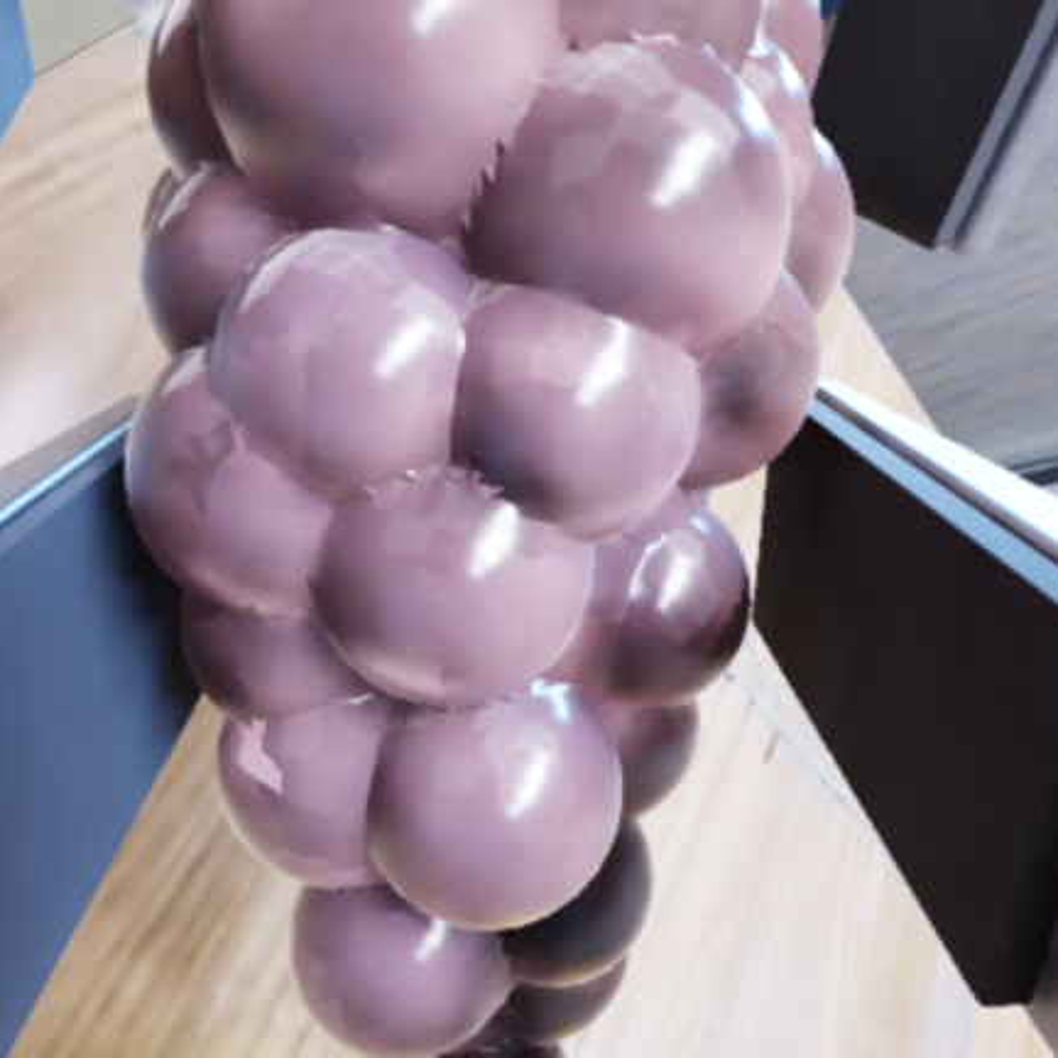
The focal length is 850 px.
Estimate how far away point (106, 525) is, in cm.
6.7
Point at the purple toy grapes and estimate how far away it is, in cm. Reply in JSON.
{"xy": [410, 637], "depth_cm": 5.4}
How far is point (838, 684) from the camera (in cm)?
7.6
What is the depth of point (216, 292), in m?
0.057
